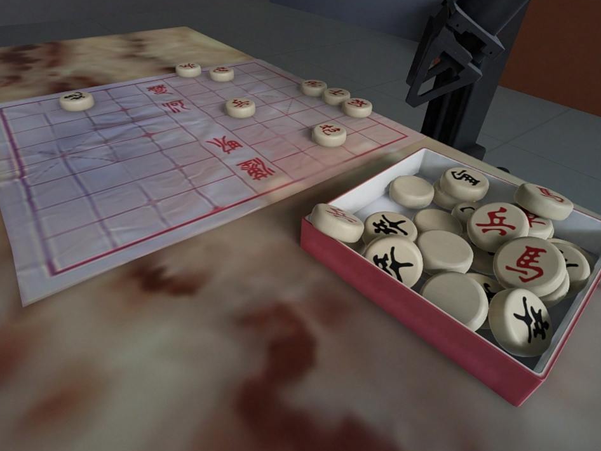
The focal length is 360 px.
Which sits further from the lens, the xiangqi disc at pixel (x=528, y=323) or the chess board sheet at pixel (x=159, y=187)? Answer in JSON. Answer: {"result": "chess board sheet"}
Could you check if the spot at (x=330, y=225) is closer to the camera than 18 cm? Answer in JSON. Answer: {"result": false}
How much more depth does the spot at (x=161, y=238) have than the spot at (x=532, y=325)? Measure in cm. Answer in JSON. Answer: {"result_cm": 8.4}
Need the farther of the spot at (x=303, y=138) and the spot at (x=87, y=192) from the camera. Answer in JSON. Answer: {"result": "spot at (x=303, y=138)"}
